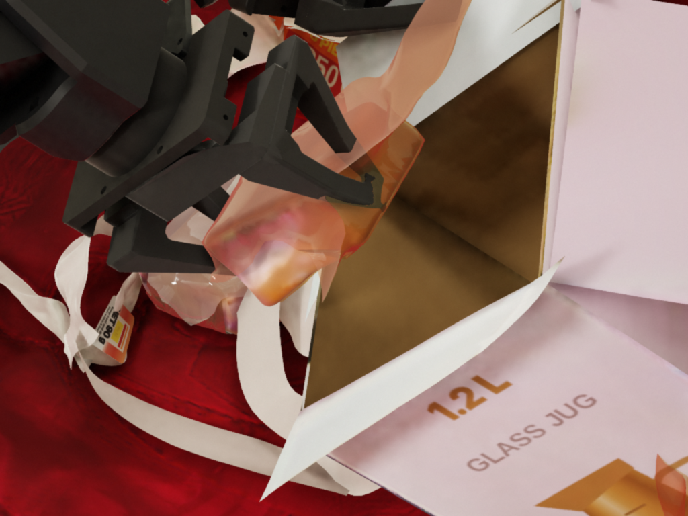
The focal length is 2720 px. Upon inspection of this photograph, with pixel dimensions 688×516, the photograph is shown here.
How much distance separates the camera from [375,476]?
1.23 metres

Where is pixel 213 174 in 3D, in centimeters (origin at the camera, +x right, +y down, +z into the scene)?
(-5.3, -3.4, 110.3)

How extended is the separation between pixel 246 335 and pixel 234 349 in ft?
0.12

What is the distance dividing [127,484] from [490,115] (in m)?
0.27

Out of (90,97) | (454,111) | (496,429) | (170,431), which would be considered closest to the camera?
(90,97)

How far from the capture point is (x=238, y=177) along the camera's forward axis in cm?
144.8

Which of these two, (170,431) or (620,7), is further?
(170,431)

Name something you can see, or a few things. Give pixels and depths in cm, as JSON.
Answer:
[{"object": "white strip", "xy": [263, 459], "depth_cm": 136.9}]

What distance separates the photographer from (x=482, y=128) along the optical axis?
1.28m

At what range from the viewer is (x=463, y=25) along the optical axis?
4.098 ft

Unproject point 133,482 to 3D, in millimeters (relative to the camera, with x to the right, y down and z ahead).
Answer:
(-107, 113, 1378)

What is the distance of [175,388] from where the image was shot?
1417 millimetres

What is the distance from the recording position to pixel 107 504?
53.86 inches

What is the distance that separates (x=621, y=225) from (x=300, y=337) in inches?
11.59

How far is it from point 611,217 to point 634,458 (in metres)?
0.13

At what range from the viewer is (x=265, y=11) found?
4.272 ft

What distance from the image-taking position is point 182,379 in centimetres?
141.9

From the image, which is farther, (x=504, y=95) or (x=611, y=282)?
(x=504, y=95)
